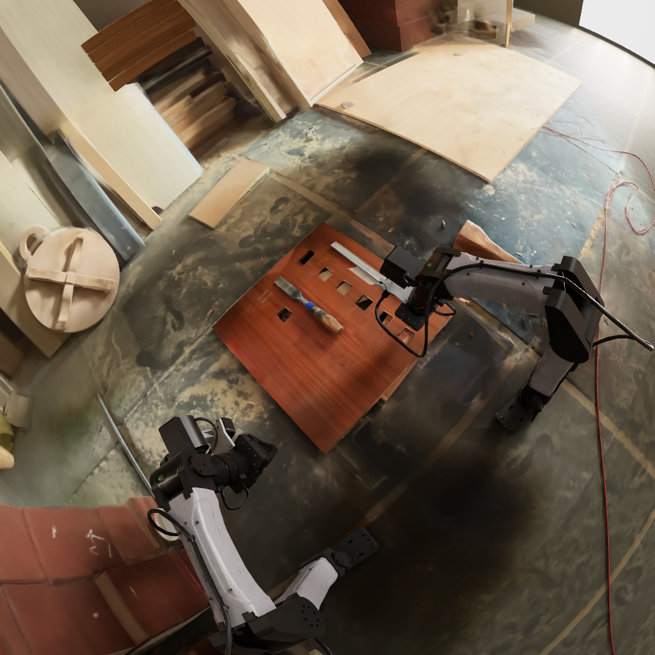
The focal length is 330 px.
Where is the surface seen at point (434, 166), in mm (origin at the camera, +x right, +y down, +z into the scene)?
(379, -573, 1039)

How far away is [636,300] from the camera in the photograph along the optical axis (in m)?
0.715

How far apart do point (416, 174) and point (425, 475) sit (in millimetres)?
947

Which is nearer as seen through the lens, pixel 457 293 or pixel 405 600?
pixel 457 293

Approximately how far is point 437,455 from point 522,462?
21.9 centimetres

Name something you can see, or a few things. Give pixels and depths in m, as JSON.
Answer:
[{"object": "long narrow strip", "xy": [357, 260], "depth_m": 0.907}, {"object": "brown wooden board", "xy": [324, 369], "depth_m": 0.814}, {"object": "light wooden plank", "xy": [222, 206], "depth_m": 1.136}]

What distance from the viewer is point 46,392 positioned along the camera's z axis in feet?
3.331

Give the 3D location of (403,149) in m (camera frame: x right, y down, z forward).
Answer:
(0.285, -0.668, 1.097)

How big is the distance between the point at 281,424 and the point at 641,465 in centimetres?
101.3

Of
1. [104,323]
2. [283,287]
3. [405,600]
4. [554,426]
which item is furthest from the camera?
[104,323]

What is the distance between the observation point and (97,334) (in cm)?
105.5

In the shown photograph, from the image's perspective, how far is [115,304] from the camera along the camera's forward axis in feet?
3.570

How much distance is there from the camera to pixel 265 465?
0.535 meters

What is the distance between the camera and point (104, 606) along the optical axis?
0.366m

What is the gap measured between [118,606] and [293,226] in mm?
1134

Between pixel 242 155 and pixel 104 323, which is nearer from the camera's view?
pixel 104 323

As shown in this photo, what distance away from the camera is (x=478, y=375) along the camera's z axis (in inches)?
29.74

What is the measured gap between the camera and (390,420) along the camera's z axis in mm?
760
